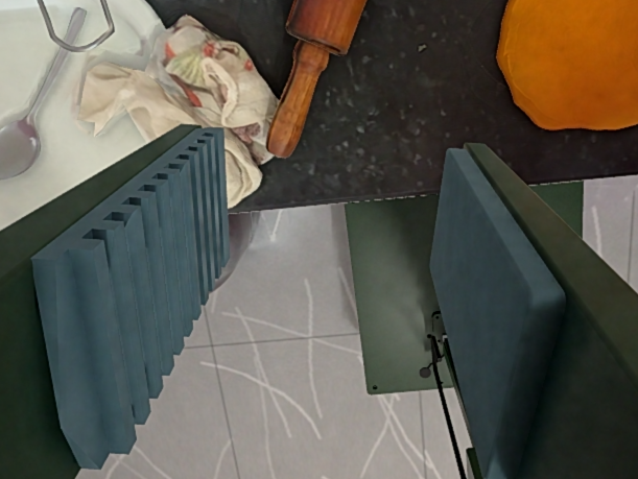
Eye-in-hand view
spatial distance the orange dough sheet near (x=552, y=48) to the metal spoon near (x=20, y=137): 18.8 in
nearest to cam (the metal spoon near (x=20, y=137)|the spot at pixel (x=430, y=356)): the metal spoon near (x=20, y=137)
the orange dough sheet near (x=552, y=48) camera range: 16.1 in
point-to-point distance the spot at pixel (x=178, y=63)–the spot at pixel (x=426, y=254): 31.2 in
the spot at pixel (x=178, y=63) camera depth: 16.1 in
